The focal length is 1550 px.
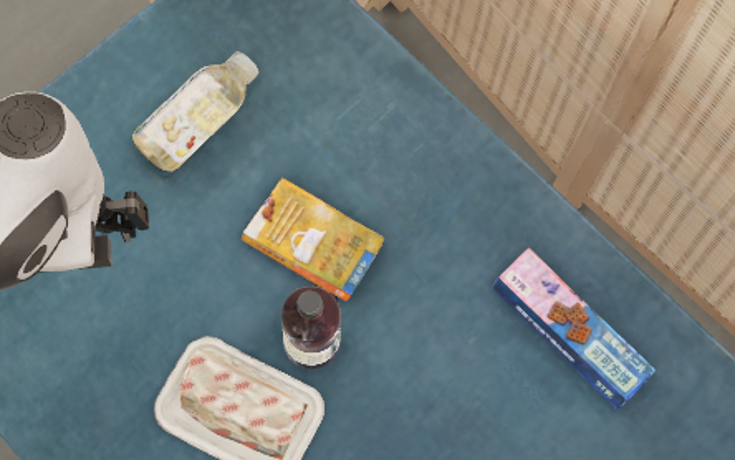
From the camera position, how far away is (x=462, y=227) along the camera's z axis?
1.93m

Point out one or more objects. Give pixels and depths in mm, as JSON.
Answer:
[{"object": "dark brown bottle", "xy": [310, 349], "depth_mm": 1770}, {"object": "pale yellow drink bottle", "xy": [209, 85], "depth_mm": 1910}, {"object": "beige food package", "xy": [265, 407], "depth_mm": 1833}]

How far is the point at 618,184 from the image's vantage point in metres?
2.52

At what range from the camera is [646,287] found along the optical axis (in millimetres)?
1914

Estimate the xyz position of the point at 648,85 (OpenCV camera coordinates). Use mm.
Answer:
(399, -206, 2180)

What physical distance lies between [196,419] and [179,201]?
28.0 centimetres

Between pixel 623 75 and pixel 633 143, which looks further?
pixel 633 143

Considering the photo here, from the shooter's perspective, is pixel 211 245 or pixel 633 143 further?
pixel 633 143

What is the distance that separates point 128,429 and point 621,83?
887 mm

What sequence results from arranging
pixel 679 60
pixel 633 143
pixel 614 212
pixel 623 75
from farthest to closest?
pixel 614 212 > pixel 633 143 > pixel 623 75 > pixel 679 60

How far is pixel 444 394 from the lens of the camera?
6.128ft

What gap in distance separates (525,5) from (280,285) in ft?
2.33

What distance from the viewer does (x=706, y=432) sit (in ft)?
6.10

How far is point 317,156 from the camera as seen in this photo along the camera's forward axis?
195.7cm

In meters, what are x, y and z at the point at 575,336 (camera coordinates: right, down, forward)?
(0.250, 0.128, 1.854)

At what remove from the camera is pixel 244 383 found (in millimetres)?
1845

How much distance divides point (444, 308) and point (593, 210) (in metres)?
0.85

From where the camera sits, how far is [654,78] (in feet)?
7.05
